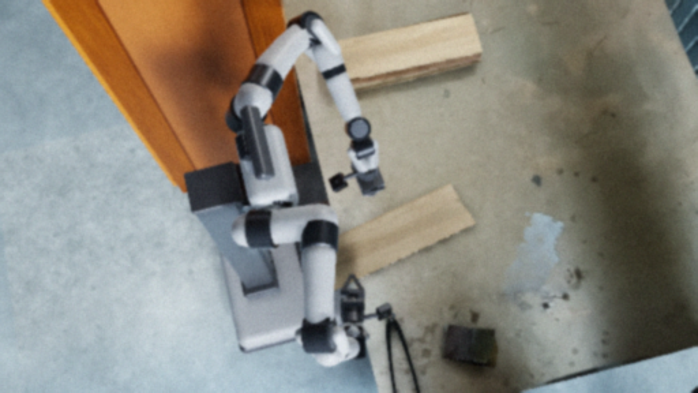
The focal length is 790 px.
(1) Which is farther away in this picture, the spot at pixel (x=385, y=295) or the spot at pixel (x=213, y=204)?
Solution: the spot at pixel (x=385, y=295)
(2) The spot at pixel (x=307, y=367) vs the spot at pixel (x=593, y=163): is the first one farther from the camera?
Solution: yes
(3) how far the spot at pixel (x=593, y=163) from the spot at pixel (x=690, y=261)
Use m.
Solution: 0.40 m
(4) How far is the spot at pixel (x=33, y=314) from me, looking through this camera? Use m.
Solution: 3.10 m
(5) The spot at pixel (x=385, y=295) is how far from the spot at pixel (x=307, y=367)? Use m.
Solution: 0.85 m
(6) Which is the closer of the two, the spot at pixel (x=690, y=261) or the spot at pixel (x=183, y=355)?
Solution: the spot at pixel (x=690, y=261)
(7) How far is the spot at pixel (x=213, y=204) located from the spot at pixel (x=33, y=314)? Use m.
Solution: 1.54 m
